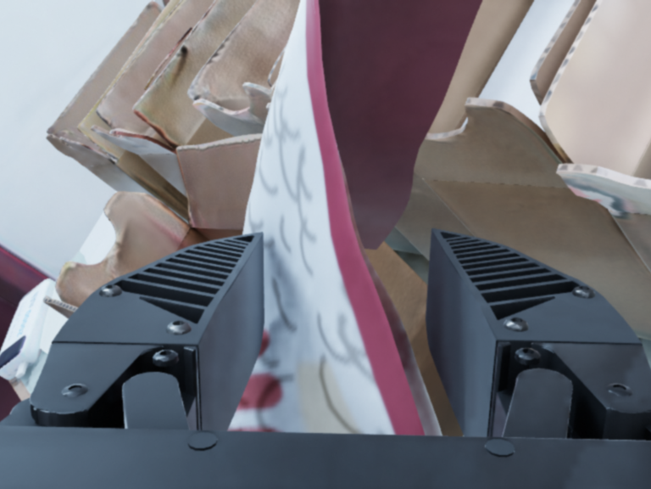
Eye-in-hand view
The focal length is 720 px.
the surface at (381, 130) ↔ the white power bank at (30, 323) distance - 36 inches
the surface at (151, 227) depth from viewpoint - 21 inches
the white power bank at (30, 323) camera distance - 39 inches
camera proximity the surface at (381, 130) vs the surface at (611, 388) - the surface at (611, 388)
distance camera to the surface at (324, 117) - 5 inches
